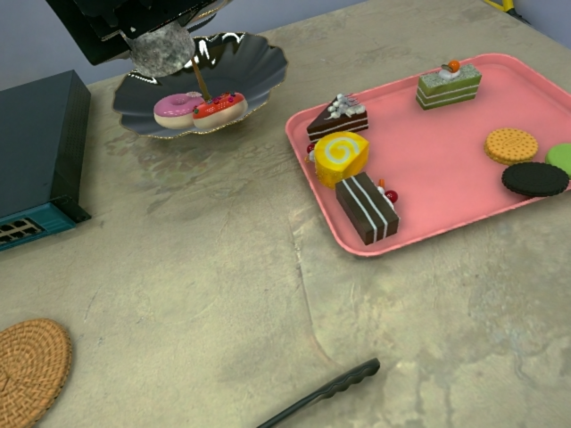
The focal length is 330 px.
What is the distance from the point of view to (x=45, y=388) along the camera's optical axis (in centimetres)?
27.1

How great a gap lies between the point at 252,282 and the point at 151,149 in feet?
0.831

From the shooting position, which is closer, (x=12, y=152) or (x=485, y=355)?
(x=485, y=355)

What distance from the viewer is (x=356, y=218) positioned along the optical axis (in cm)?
30.1

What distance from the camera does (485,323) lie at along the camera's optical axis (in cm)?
25.8

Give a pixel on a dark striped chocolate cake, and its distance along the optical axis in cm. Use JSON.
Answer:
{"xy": [369, 225], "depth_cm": 29.4}

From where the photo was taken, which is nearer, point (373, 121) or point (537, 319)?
point (537, 319)

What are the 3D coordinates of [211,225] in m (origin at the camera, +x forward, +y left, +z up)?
(0.355, 0.079, -0.012)

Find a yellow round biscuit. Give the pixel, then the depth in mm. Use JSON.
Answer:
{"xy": [500, 141], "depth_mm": 344}

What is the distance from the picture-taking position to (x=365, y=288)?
0.947 ft

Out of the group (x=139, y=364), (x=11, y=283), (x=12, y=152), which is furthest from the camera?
(x=12, y=152)

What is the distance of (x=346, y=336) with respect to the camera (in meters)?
0.267

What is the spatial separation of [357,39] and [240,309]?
0.463 m

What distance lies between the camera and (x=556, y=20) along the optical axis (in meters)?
0.486

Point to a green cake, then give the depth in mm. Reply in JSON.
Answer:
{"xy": [443, 86], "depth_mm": 382}

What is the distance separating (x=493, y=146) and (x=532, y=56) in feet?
0.676

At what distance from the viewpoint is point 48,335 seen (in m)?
0.298

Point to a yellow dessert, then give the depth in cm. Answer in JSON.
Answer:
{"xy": [334, 162], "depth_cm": 33.5}

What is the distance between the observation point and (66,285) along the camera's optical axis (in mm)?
337

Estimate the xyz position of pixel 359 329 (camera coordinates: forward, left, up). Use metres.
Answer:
(0.269, -0.060, -0.094)

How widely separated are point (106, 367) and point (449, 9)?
0.681 metres

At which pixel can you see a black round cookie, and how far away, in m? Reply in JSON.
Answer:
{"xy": [522, 179], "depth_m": 0.309}
